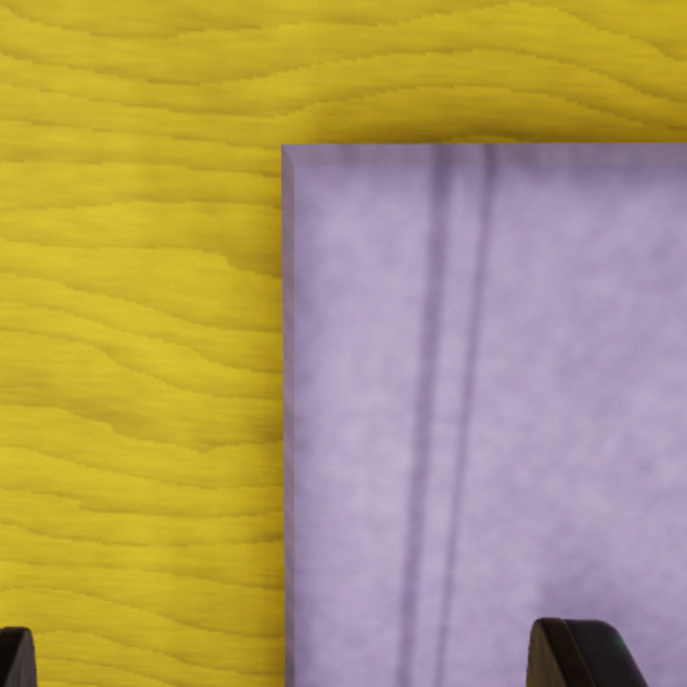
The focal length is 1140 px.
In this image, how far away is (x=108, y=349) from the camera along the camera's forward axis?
12.6 cm

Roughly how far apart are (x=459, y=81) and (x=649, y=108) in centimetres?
2.0

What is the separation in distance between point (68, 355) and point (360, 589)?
0.043 metres

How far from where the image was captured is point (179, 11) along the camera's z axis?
11.1cm

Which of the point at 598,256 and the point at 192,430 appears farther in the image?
the point at 192,430

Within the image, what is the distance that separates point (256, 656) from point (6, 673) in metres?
0.069

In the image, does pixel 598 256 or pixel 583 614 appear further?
pixel 583 614

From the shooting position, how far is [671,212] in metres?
0.108

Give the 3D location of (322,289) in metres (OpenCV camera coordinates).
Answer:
(-0.002, -0.005, 0.111)

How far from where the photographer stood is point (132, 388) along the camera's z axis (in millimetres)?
128

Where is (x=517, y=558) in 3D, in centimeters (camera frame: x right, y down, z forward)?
(2.0, 2.5, 13.1)

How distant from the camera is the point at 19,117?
0.115m

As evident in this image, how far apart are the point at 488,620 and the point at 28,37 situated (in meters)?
0.084

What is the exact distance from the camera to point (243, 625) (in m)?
0.143

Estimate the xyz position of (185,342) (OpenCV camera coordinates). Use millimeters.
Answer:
(-18, 0, 126)

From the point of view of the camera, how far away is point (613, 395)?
11.9 cm

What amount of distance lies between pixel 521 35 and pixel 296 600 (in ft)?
0.223

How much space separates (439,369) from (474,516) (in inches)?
0.80

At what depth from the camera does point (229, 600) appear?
14.2cm

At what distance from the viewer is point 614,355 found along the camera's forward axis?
0.116m
